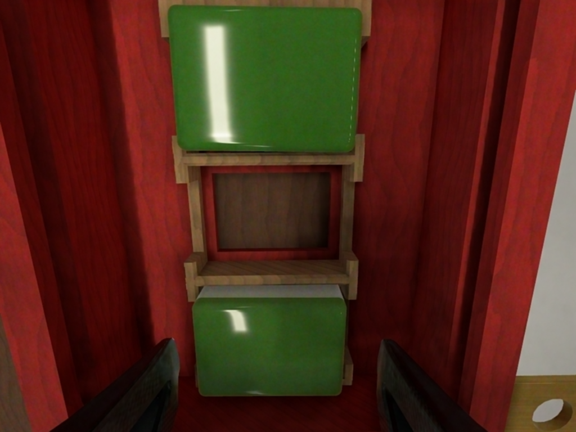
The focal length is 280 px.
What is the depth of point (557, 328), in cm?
23.4
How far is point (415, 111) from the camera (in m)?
0.104
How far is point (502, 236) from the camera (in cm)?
7.3
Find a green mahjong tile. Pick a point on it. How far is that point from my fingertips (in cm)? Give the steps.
Where the fingertips would meet: pixel (275, 355), depth ≈ 9.4 cm
Green mahjong tile: pixel (297, 53), depth ≈ 7.6 cm
Ahead = object depth - fingertip depth = 7.6 - 9.4 = -1.8 cm
Right of the fingertips ≈ 0.7 cm
Down from the fingertips ≈ -9.0 cm
Total distance = sqrt(ahead^2 + right^2 + down^2) = sqrt((-1.8)^2 + 0.7^2 + (-9.0)^2) = 9.2 cm
